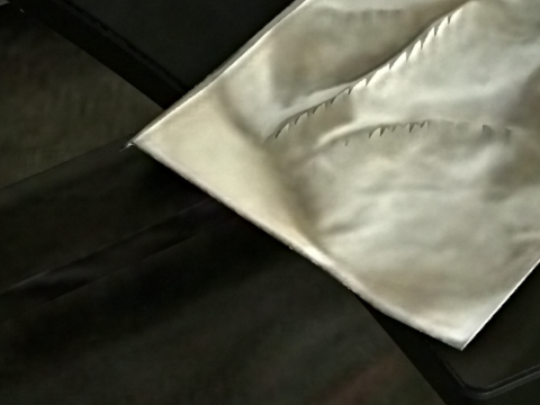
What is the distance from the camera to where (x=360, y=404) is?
57.19 inches

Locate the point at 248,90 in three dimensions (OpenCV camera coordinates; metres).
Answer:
(-0.005, -0.028, 0.626)

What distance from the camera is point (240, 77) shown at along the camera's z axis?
628mm

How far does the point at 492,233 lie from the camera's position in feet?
1.935

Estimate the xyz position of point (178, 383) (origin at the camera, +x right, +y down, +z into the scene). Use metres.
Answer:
(-0.054, 0.106, 1.474)

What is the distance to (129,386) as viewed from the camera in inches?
58.05

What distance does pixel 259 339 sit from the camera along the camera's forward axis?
1.493 metres

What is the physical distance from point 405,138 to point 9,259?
33.26 inches

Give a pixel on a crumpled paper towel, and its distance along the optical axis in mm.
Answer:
(422, 64), 631 mm

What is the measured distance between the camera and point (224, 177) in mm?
604

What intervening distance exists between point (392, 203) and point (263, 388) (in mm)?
873

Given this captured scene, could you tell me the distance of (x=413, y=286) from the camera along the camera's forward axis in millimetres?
579

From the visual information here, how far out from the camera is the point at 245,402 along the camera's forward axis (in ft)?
4.790
